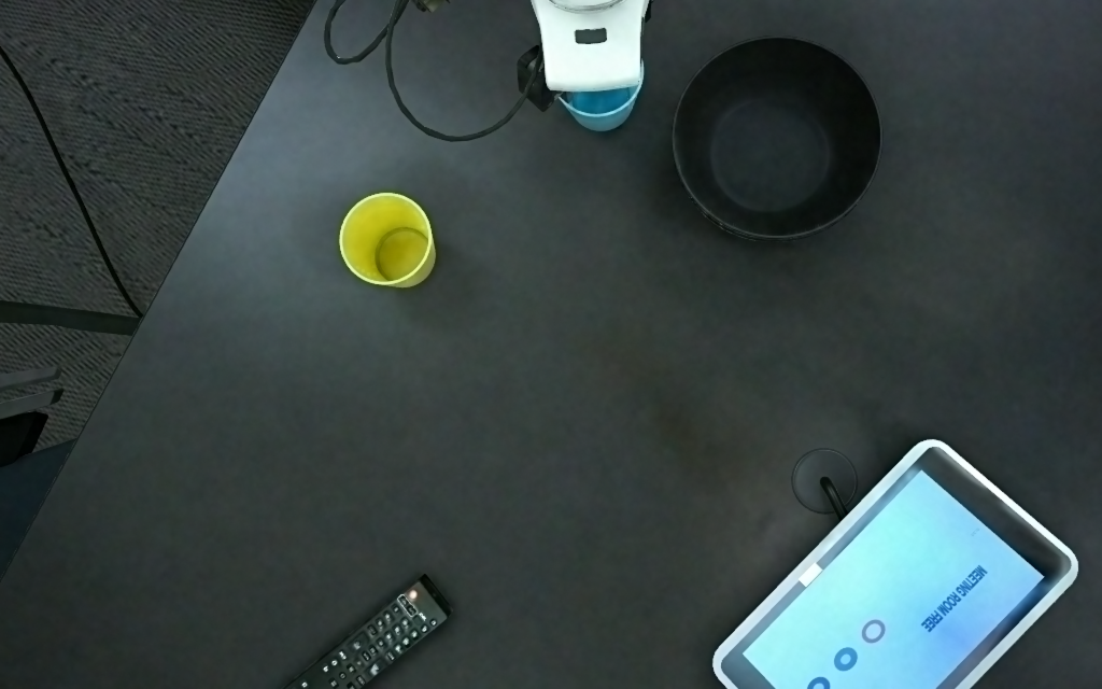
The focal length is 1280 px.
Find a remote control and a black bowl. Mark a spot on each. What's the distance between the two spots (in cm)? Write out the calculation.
Remote control: pixel (408, 627), depth: about 108.7 cm
Black bowl: pixel (808, 143), depth: about 110.6 cm
Offset in the image plane: about 53.7 cm
Depth offset = 110.6 - 108.7 = 1.9 cm
Total distance = sqrt(offset in the image plane^2 + depth offset^2) = sqrt(53.7^2 + 1.9^2) = 53.7 cm
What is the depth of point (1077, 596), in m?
1.060
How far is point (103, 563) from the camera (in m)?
1.133
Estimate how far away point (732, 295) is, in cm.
111.4
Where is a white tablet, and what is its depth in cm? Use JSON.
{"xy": [962, 598], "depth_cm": 100.1}
